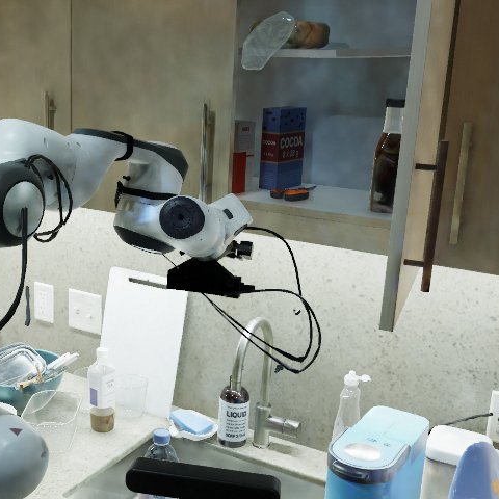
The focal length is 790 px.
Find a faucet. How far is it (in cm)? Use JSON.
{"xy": [268, 420], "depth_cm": 192.7}
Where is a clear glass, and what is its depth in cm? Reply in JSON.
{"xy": [133, 393], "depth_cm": 203.2}
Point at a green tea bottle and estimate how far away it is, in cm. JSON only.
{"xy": [105, 386], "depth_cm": 195.8}
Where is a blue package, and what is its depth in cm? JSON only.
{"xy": [274, 167], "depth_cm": 169.8}
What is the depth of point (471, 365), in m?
1.707
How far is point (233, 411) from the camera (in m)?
1.915
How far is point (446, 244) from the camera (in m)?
1.393
